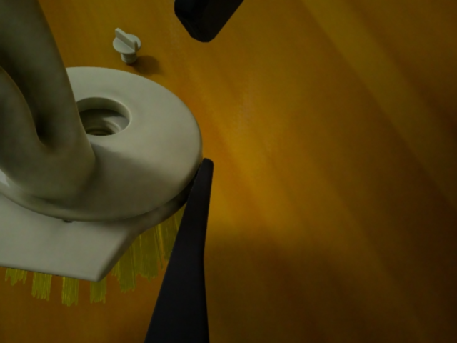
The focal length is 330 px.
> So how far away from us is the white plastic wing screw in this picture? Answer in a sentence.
The camera is 23.8 centimeters from the white plastic wing screw.
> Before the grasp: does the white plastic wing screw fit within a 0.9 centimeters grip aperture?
No.
